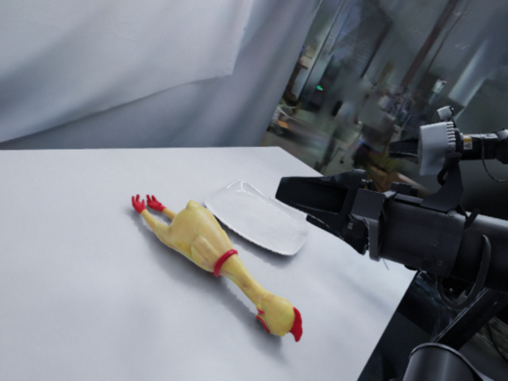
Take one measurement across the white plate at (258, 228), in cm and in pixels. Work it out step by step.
True size ≈ 23.8 cm
Edges: (215, 192), (303, 243)
Apparent size = √((303 - 215)² + (243 - 192)²) = 102 px
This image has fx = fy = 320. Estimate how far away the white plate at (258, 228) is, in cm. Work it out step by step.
Depth = focal length × true size / apparent size = 320 × 23.8 / 102 = 74.7 cm
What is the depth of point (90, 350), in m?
0.351
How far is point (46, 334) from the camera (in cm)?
34.7
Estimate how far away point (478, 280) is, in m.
0.227
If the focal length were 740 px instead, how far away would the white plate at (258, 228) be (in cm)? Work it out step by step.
Depth = focal length × true size / apparent size = 740 × 23.8 / 102 = 172.7 cm
